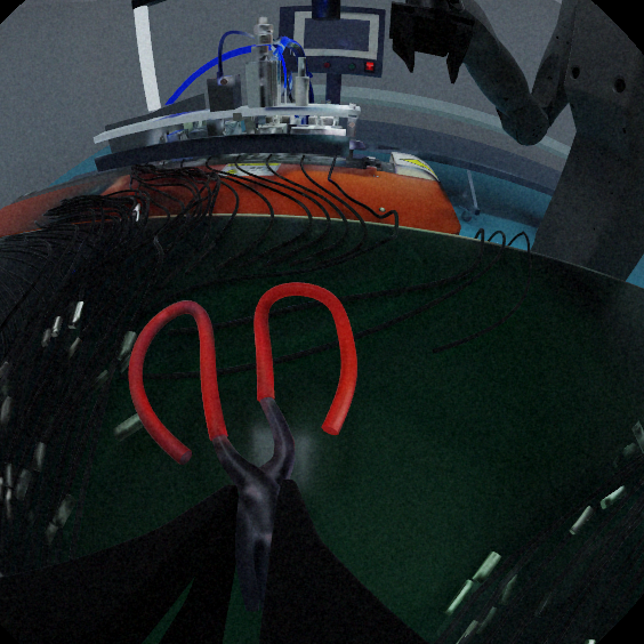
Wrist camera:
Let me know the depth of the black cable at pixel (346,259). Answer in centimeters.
I'd estimate 20.9 centimeters.
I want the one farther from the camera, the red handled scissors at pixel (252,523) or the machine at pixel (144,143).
Probably the machine.
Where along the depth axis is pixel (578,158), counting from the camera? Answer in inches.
Depth: 13.9 inches.
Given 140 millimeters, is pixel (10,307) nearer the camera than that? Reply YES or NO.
NO.
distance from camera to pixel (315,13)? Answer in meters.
Its depth is about 0.256 meters.
